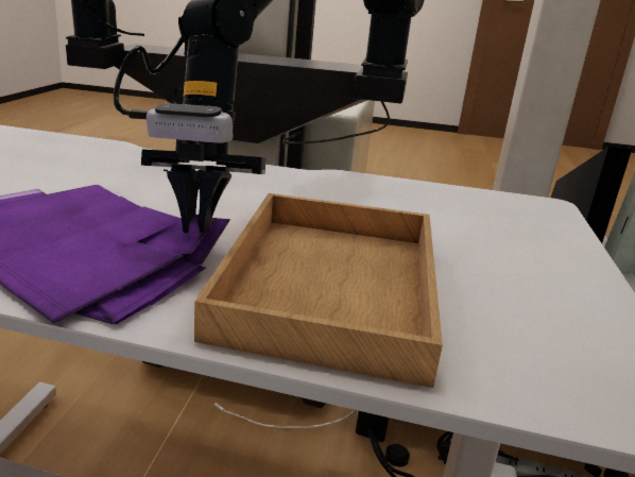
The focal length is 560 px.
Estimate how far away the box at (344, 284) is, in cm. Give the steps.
True size ≈ 21.1 cm
Opposite edges: (222, 261), (438, 302)
Apparent size = √((438 - 222)² + (302 - 261)²) = 220 px
Depth = focal length · true size / apparent size = 560 · 21.1 / 220 = 53.7 cm
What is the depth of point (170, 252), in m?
0.622
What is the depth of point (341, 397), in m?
0.465
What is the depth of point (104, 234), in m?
0.684
